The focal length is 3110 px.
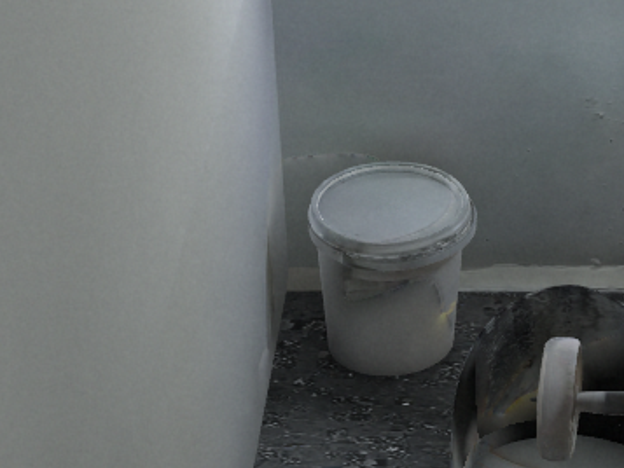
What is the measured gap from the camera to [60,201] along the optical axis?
153.9cm

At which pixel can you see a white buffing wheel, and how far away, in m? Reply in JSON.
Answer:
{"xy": [551, 442], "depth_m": 2.137}

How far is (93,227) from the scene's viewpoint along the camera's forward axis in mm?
1632

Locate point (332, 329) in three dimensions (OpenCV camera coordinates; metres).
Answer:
(0.016, 0.073, 2.406)

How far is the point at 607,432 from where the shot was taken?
2292 millimetres

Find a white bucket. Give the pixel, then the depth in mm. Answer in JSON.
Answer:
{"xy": [418, 295], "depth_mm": 2358}

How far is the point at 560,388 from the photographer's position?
2126 millimetres

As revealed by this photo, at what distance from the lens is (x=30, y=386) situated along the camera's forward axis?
1.467 m

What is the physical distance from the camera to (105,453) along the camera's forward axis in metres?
1.673

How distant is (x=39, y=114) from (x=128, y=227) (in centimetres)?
26.5

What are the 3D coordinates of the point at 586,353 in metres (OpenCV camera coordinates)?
(0.200, 0.087, 2.268)

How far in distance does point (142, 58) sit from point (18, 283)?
37.4 centimetres

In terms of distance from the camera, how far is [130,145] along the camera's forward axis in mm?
1747

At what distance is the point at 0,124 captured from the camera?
139.6 cm
